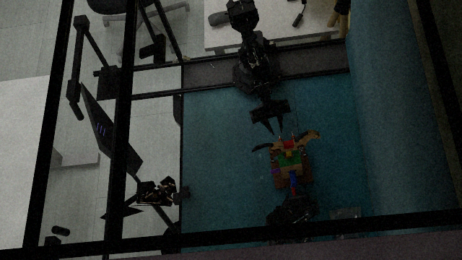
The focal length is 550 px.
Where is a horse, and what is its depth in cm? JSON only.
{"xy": [304, 139], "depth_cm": 188.0}
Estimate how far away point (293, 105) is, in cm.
223.1
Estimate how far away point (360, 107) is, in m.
2.13
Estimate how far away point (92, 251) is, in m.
0.94
